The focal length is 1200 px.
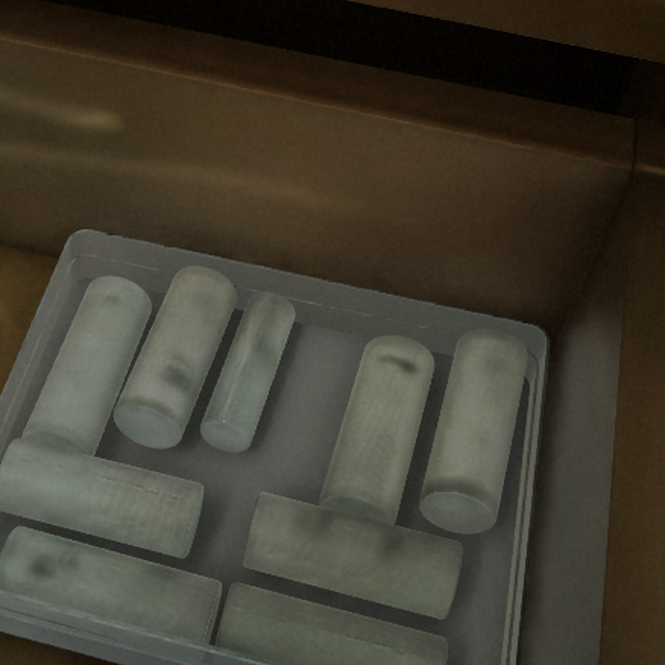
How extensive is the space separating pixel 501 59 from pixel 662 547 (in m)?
0.26

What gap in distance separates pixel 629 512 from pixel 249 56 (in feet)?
0.42

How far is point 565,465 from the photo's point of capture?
25.2cm

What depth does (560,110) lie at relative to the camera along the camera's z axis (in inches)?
10.59

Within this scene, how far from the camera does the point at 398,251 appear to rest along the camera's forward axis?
11.46 inches

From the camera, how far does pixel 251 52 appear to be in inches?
10.63

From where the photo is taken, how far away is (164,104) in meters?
0.27

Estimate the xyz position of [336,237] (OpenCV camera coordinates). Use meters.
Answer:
(0.000, -0.023, 0.292)

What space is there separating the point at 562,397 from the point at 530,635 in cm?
5.7

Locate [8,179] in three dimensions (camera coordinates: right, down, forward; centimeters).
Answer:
(-8.2, -3.9, 29.9)

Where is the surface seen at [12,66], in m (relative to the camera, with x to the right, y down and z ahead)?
(-0.073, -0.061, 0.269)

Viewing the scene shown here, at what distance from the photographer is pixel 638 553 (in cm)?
20.0

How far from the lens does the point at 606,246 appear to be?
0.27 m

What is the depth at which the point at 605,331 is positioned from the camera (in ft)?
0.81

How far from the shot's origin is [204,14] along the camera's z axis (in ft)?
1.44
